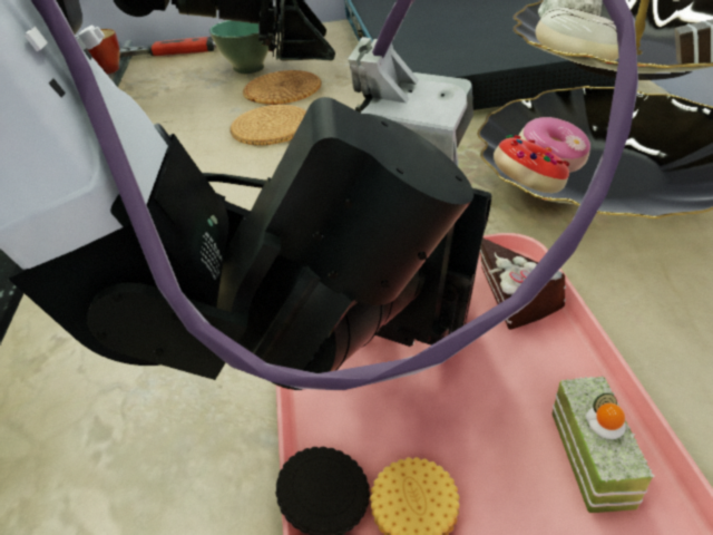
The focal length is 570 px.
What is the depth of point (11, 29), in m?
0.166
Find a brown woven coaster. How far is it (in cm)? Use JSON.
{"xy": [246, 125], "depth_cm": 69.3}
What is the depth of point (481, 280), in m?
0.444
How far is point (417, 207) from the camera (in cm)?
20.4
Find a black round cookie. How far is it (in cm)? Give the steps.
Position in the image: (308, 497)
Edges: (276, 490), (368, 490)
Apparent size = 368 − 276 = 92 px
True size ≈ 5.0 cm
Distance = focal length × true size / apparent size = 570 × 5.0 / 92 = 31.0 cm
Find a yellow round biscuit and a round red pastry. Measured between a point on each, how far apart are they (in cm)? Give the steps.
Yellow round biscuit: at (420, 512), depth ≈ 29.4 cm
Round red pastry: at (555, 172), depth ≈ 48.3 cm
Offset in the image plane ≈ 24.9 cm
Depth offset = 48.3 − 29.4 = 18.9 cm
Total distance = √(offset in the image plane² + depth offset²) = √(24.9² + 18.9²) = 31.3 cm
